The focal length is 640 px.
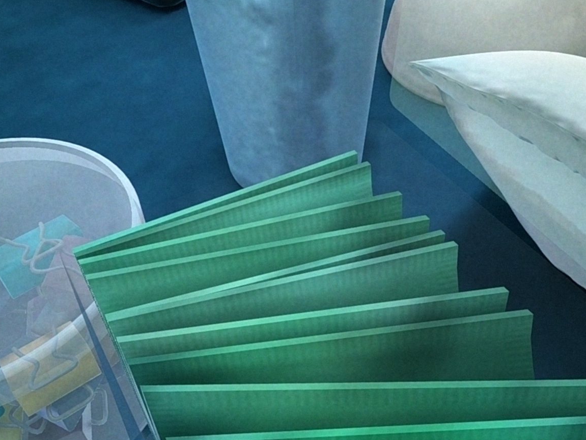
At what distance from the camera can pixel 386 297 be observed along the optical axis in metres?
0.148

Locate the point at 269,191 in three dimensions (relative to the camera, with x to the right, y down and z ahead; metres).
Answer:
(-0.006, -0.007, 0.160)

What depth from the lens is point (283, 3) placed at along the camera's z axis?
20.9 centimetres

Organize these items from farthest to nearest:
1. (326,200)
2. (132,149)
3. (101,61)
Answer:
(101,61) → (132,149) → (326,200)

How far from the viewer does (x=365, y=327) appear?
0.136 metres

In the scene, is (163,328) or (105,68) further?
(105,68)

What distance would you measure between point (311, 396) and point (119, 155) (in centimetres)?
22.3

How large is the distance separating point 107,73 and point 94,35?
47 mm

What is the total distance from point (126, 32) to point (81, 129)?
98 mm

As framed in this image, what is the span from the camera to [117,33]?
1.317 ft

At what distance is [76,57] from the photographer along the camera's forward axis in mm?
383

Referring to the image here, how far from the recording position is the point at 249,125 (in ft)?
0.833

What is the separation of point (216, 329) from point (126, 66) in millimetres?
278

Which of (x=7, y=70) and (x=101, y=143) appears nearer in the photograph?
(x=101, y=143)

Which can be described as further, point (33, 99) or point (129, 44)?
point (129, 44)

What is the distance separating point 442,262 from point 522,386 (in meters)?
0.036

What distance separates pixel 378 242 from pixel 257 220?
0.101 ft

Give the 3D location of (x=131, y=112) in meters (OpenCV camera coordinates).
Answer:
(-0.085, -0.056, 0.341)

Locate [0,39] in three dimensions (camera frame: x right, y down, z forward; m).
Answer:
(-0.182, -0.112, 0.403)

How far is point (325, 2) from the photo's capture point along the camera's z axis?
211mm

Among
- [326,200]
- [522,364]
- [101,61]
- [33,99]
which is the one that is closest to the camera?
[522,364]

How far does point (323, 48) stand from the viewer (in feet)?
0.737

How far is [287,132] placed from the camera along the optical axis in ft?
0.826
